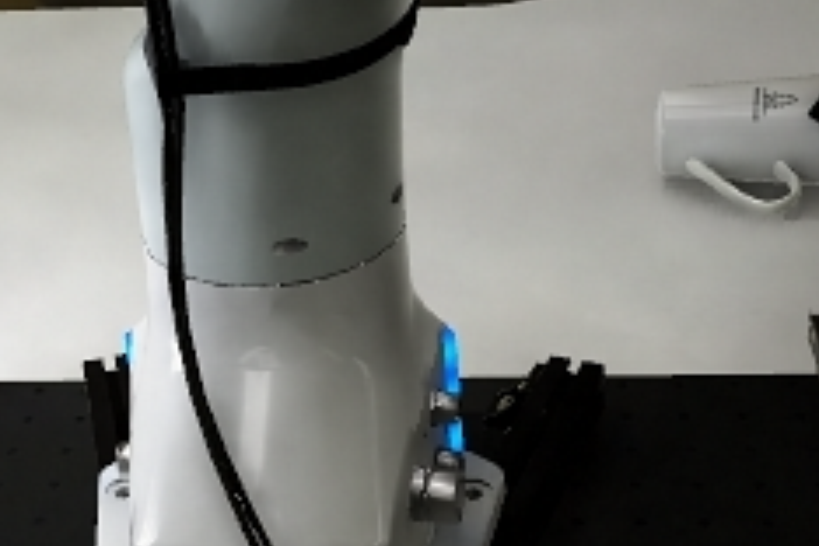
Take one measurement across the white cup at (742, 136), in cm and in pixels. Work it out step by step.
True size ≈ 9.9 cm
Opposite edges: (742, 80), (742, 205)
Apparent size = 205 − 80 = 125 px
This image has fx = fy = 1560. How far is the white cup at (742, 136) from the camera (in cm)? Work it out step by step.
Depth = focal length × true size / apparent size = 1560 × 9.9 / 125 = 123.6 cm
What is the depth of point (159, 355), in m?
0.635
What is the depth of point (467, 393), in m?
0.860
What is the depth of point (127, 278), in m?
1.158
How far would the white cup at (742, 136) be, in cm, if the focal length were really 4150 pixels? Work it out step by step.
Depth = focal length × true size / apparent size = 4150 × 9.9 / 125 = 328.7 cm
